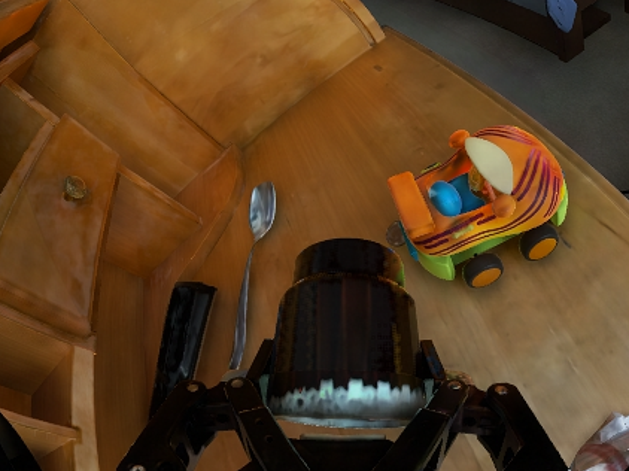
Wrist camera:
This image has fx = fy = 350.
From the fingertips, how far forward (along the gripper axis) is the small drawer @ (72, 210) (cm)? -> 4.7 centimeters
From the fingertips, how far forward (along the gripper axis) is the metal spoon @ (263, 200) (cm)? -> 22.2 centimeters
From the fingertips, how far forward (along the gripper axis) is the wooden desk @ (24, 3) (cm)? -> 6.0 centimeters
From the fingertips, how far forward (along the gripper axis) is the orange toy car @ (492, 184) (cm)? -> 2.9 centimeters
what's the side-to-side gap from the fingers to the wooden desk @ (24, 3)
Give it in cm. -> left: 32.5 centimeters
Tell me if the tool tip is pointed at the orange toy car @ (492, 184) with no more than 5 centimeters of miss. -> nope
